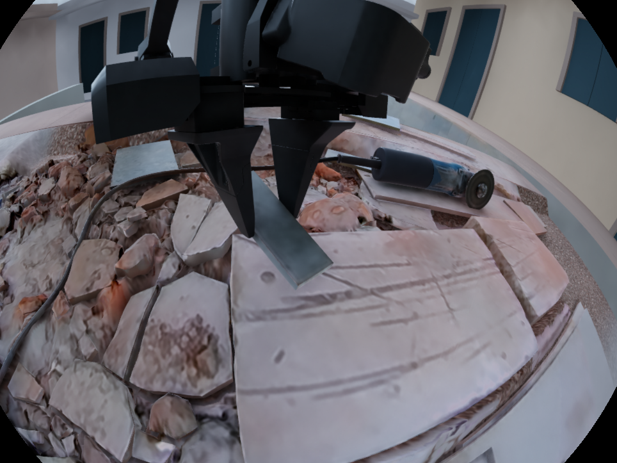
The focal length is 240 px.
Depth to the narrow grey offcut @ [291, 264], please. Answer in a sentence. The distance between the camera and the narrow grey offcut @ [291, 264] comes out to 141 millimetres.
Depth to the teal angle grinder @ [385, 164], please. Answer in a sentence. The distance between the camera and the teal angle grinder @ [385, 164] comes out to 359 millimetres.
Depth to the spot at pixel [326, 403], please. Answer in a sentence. The distance between the camera and the spot at pixel [326, 403] comes out to 116 millimetres.
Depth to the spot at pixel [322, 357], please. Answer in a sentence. The distance between the camera and the spot at pixel [322, 357] comes out to 139 millimetres.
